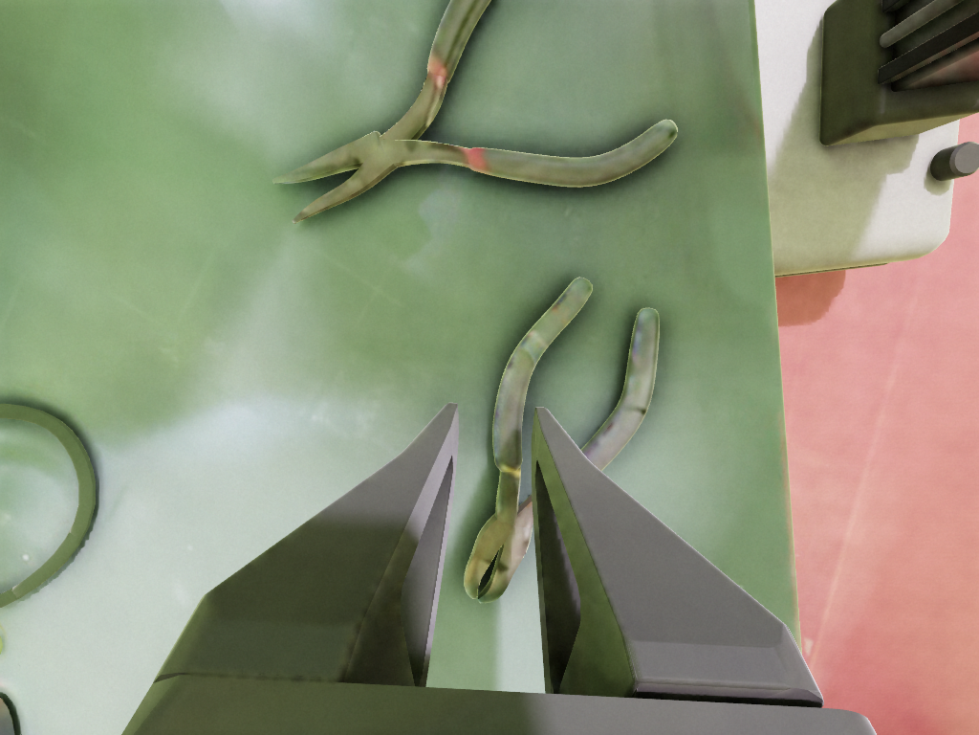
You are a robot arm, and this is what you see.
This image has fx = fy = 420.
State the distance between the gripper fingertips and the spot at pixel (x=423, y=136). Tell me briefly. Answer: Around 3.4 inches, I'd say.
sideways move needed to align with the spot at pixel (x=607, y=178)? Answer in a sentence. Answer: That's 1.2 inches right.
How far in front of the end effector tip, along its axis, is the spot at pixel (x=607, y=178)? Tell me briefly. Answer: Estimated 1.5 inches.
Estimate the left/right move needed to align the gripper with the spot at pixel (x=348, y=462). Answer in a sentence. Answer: My estimate is 2.0 inches left.
